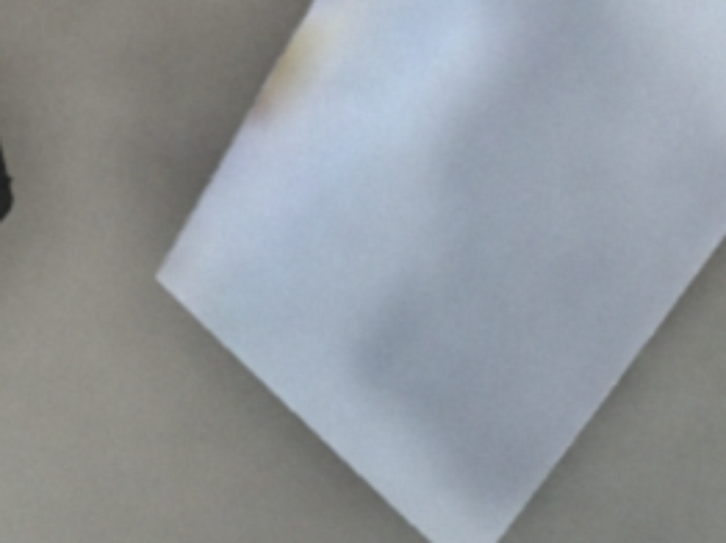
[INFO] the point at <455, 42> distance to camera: 7.9 centimeters.
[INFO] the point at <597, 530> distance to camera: 9.6 centimeters.
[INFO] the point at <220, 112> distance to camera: 8.9 centimeters.
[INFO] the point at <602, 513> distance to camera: 9.5 centimeters.
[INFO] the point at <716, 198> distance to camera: 8.0 centimeters.
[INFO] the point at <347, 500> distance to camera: 9.9 centimeters.
